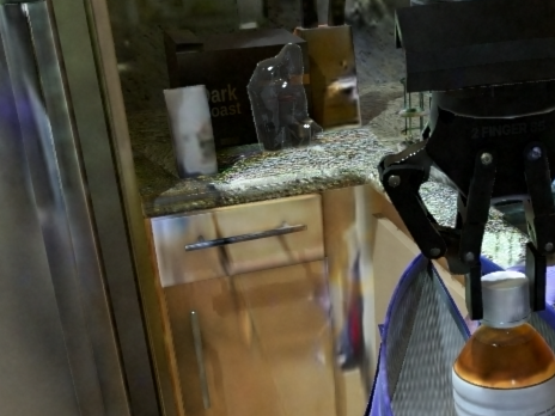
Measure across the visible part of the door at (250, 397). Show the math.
Physical span ≈ 29.5 cm
Edge pixels: (184, 409), (334, 384)
Span in the image = √((334 - 184)² + (409 - 384)²) = 152 px
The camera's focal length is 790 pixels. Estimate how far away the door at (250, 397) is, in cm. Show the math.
Distance from the camera = focal length × physical span / span in the image = 790 × 29.5 / 152 = 153.3 cm
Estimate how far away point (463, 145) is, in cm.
40.7
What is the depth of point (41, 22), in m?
1.03
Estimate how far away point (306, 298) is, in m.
1.47
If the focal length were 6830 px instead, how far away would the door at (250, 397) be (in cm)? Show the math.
Distance from the camera = focal length × physical span / span in the image = 6830 × 29.5 / 152 = 1325.6 cm
